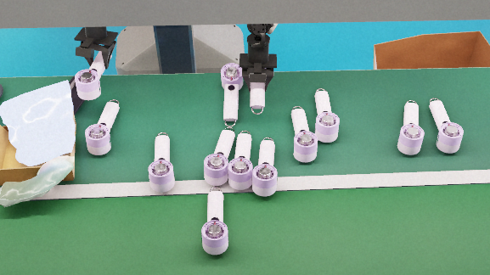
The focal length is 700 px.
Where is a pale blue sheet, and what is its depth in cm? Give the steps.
Location: (47, 131)
Endpoints: (8, 136), (72, 115)
Apparent span = sqrt((72 - 8)^2 + (136 - 115)^2) = 67 px
Real span ≈ 18.4 cm
Depth = focal length * real span / apparent span = 700 * 18.4 / 67 = 192.2 cm
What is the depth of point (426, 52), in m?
2.710
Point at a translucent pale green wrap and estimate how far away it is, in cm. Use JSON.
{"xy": [56, 171], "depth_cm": 178.3}
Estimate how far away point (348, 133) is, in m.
1.977
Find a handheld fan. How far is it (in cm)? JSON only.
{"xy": [328, 130], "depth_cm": 191.0}
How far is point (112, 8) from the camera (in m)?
0.755
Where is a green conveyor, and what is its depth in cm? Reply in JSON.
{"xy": [358, 270], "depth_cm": 172.1}
